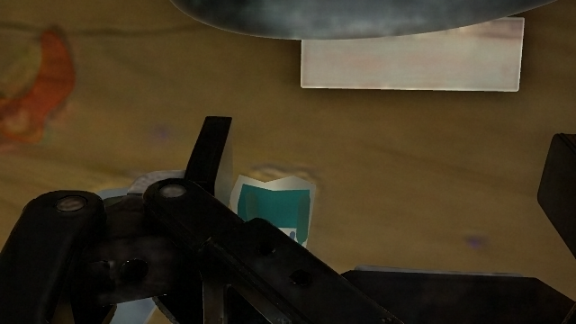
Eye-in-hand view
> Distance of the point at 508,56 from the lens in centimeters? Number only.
19.8
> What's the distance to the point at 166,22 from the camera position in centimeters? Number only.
21.5
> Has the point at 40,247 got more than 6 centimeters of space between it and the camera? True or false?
true
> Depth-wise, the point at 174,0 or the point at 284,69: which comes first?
point at 174,0
